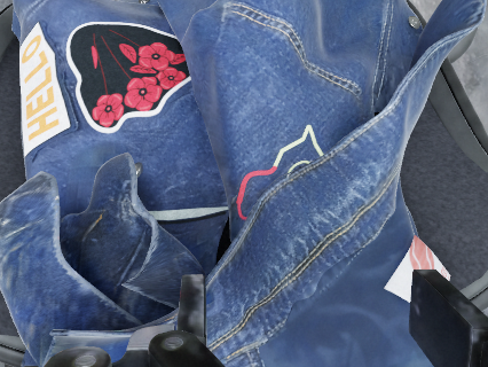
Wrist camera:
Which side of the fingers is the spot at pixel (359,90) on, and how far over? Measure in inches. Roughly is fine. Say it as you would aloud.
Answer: right: three inches
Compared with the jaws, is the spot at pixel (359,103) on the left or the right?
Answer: right
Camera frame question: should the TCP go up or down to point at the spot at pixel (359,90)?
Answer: up
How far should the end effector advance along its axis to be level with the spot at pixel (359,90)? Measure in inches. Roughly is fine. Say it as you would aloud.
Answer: nine inches
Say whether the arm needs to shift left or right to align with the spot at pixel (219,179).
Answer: left
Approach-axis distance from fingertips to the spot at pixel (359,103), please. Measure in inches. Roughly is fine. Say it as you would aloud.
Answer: nine inches
